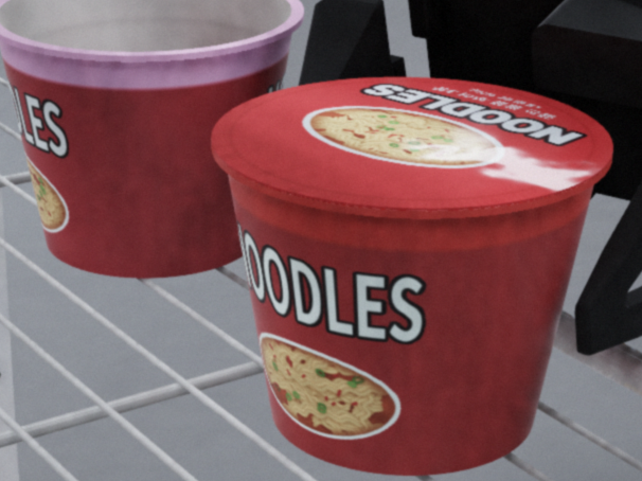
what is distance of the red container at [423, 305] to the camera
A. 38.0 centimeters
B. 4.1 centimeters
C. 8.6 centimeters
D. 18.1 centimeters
A
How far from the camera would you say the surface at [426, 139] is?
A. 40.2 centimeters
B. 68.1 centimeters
A
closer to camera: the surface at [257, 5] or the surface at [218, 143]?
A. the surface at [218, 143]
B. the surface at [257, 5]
A
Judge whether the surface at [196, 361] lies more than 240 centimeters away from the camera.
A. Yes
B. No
B
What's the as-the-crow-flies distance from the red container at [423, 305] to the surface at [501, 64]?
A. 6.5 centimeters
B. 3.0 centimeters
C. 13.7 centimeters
C
